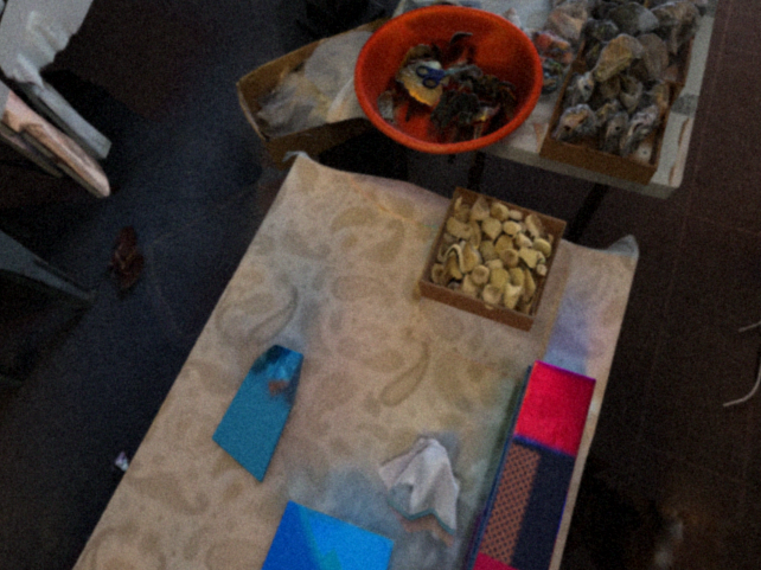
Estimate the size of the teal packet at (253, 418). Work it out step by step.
Physical size ≈ 21.9 cm
Endpoints: (237, 460), (283, 347)
Apparent size = √((283 - 237)² + (460 - 347)²) = 122 px
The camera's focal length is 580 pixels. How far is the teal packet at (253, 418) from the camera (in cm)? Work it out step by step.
Distance from the camera = focal length × physical size / apparent size = 580 × 21.9 / 122 = 104.1 cm
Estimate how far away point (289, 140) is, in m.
1.492
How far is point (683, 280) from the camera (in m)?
1.887
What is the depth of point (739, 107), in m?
2.162
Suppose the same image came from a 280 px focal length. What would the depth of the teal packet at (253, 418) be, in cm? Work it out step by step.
Distance from the camera = focal length × physical size / apparent size = 280 × 21.9 / 122 = 50.3 cm
